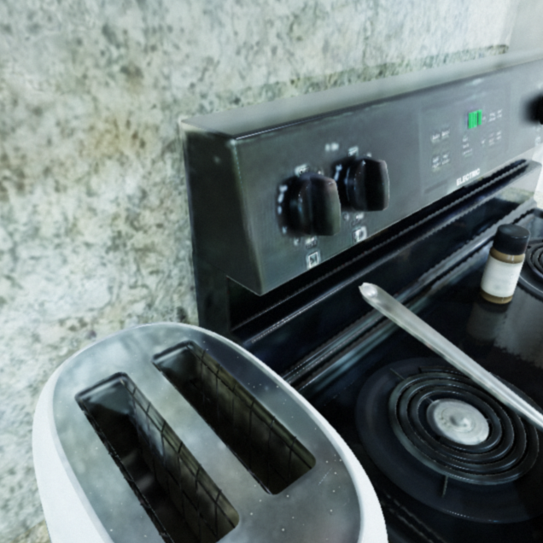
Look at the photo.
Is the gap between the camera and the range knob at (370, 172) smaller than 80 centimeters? Yes
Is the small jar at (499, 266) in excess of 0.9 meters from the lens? No
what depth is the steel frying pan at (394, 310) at Roughly 47.5 centimeters
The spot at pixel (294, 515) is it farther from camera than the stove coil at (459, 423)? No
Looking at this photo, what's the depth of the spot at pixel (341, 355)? Roughly 55.6 centimeters
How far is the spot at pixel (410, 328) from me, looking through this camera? Roughly 45.8 centimeters
